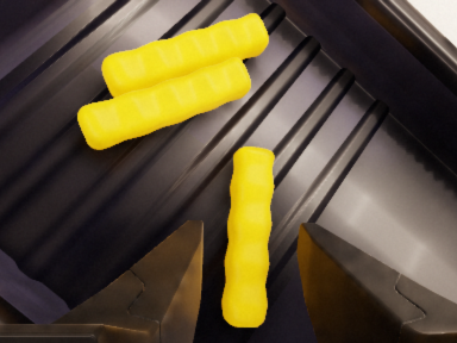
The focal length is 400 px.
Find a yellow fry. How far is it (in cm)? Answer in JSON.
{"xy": [240, 309], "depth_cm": 11.1}
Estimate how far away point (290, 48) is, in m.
0.15
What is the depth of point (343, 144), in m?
0.14
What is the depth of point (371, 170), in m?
0.14
